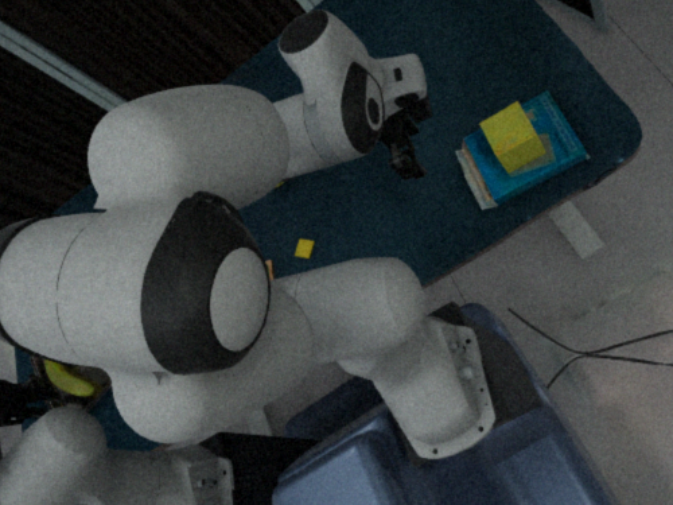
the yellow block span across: 70 millimetres.
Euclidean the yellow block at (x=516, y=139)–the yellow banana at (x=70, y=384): 1051 millimetres.
